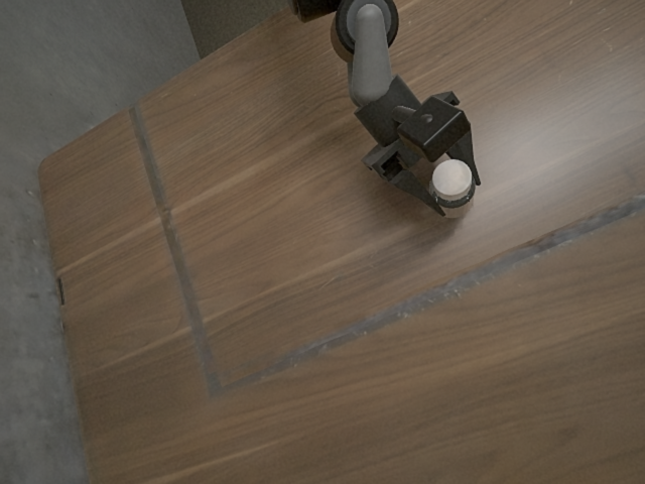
- What's the camera depth reading for the spot at pixel 455,39? Reply in plain English.
- It's 0.495 meters away.
- What is the true 3D distance from the spot at pixel 521,255 to the spot at pixel 207,120? Reply in plain English.
- About 0.473 meters, straight-line.
- What distance separates the spot at pixel 575,129 from the camera? Reply in plain English.
- 0.433 meters.
- Is the spot at pixel 207,120 set back farther from the camera than the spot at pixel 501,103? True or false?
- True
- what is distance of the spot at pixel 435,224 to the camera
Reply in plain English.
- It's about 0.461 meters away.
- i need the depth for the spot at pixel 521,255
Reply in plain English.
- Its depth is about 0.427 meters.
- How far does the spot at pixel 325,355 lie from the point of view of this shot? Reply in plain English.
- Somewhere near 0.474 meters.
- distance the spot at pixel 435,224 and the spot at pixel 501,103
Reply in plain English.
- roughly 0.164 meters
